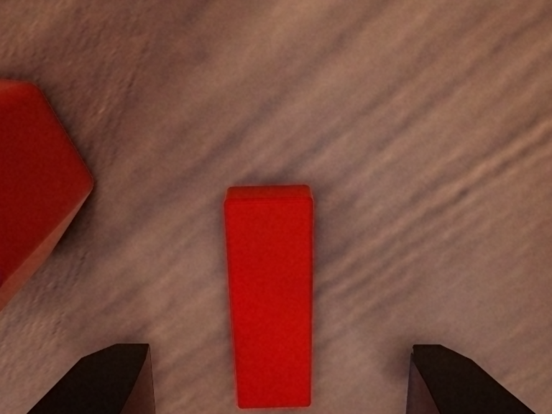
1. At what distance from the camera does the surface at (47, 80) appear, in inches? Format: JSON
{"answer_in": 3.8}
2. How far are the surface at (318, 39) and the surface at (144, 406) from each other, in inches? Format: JSON
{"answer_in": 3.0}
3. Along the viewing direction, how far away is the surface at (144, 406), in inches? Format: JSON
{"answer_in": 3.9}
4. What's the z-distance of the surface at (346, 285) from the camera, in inches? Format: JSON
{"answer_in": 4.4}
5. Based on this photo, what's the distance between the surface at (346, 285) and the surface at (461, 53), in inches? Format: JSON
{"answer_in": 2.0}
